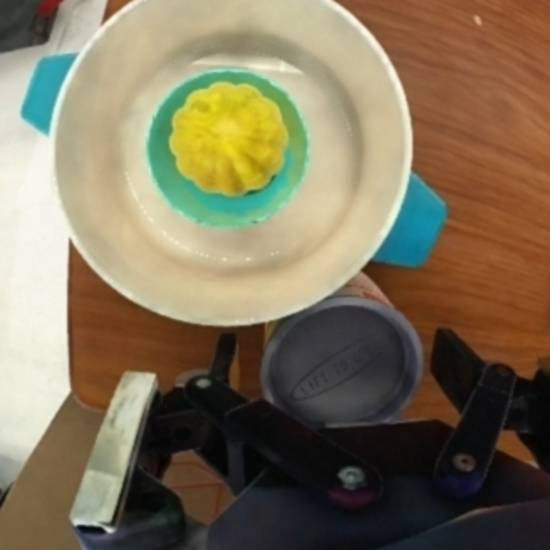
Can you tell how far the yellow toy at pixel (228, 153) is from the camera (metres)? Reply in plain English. Somewhere near 0.083 meters.
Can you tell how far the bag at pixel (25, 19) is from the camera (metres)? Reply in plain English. Somewhere near 0.649 meters.
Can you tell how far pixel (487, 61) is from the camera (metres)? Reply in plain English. Somewhere near 0.161 meters.
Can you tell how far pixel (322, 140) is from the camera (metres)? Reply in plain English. Somewhere near 0.170 meters.
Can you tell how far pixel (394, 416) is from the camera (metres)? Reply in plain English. Somewhere near 0.149 meters.
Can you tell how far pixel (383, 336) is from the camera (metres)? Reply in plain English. Somewhere near 0.148 meters.
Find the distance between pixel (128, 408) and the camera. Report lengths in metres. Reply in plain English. It's about 0.091 meters away.
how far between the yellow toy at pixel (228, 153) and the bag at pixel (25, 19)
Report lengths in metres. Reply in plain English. ~1.010 meters
